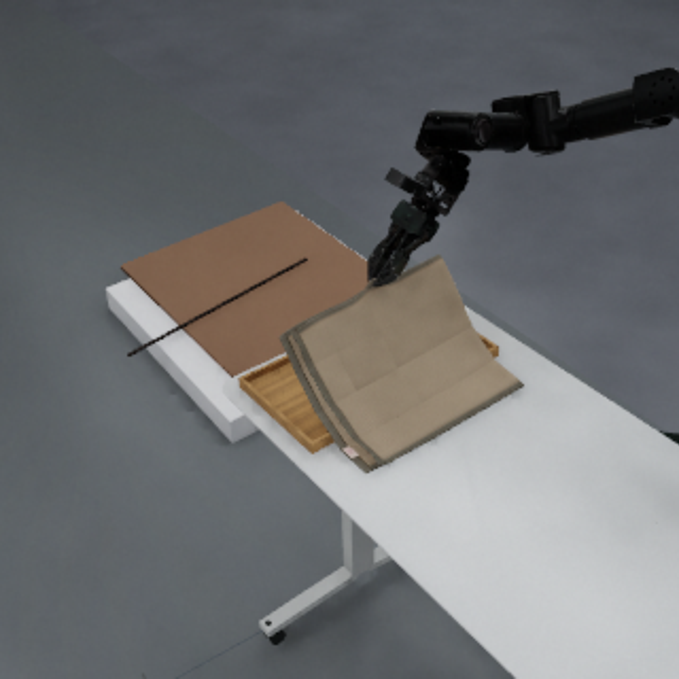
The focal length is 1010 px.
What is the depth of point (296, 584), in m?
2.68
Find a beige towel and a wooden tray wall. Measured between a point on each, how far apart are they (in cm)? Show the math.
Beige towel: pixel (351, 359), depth: about 200.2 cm
Wooden tray wall: pixel (287, 423), depth: about 197.8 cm
Difference in the image plane: about 17.8 cm
Depth difference = 200.2 - 197.8 = 2.4 cm
Total distance = sqrt(difference in the image plane^2 + depth difference^2) = sqrt(17.8^2 + 2.4^2) = 18.0 cm
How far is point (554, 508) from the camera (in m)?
1.78
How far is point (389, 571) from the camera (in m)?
2.69
